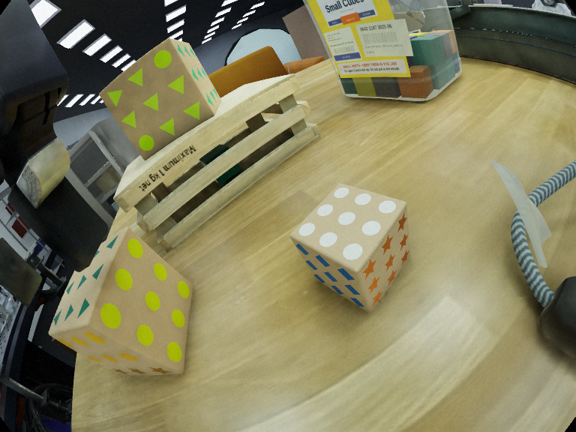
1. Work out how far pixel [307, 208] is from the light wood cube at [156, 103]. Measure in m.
0.131 m
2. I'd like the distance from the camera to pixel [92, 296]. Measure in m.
0.067 m
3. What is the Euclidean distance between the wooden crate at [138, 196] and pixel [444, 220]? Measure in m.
0.178 m
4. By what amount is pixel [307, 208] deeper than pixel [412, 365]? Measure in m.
0.079 m
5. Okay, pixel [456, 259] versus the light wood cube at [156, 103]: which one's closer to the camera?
pixel [456, 259]
